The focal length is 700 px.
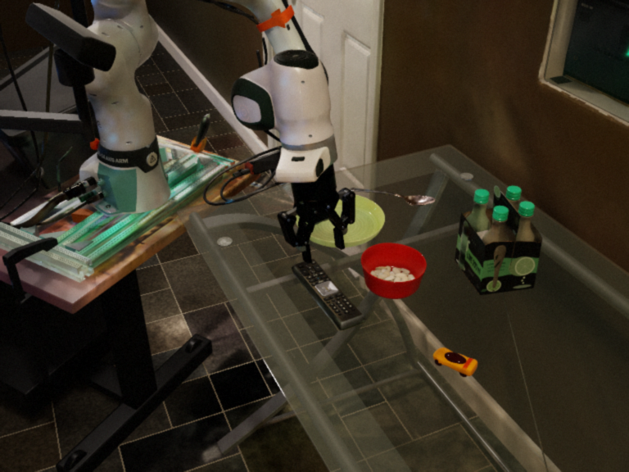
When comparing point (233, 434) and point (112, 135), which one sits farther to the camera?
point (233, 434)

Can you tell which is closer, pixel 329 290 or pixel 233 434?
pixel 329 290

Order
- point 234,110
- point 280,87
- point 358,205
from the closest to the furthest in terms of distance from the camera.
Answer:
point 280,87
point 234,110
point 358,205

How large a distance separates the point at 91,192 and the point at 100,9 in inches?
14.38

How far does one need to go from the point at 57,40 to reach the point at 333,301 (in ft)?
2.14

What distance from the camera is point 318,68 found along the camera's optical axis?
1.06m

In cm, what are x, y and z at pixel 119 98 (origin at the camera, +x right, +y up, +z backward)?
(-37.1, 26.1, -132.4)

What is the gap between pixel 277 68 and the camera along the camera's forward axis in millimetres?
1051

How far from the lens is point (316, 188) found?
1131 mm

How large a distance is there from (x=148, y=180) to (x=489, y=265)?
28.19 inches

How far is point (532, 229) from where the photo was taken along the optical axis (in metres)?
1.26

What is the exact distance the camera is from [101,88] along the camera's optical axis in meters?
1.27

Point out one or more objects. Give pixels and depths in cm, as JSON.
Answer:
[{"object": "bottle", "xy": [474, 218], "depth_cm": 126.3}, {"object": "red bowl", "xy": [388, 291], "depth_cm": 124.0}, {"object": "small toy", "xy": [465, 370], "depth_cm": 109.3}, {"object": "remote control", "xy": [303, 273], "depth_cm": 127.7}, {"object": "spoon", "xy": [423, 201], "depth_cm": 152.4}]

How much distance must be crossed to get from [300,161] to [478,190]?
35.9 cm

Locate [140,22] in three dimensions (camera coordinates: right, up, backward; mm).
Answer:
(-330, 404, -1320)

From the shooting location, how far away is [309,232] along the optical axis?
1180 mm

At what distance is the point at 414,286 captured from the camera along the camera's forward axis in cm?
124.5

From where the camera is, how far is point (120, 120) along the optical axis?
4.485 feet
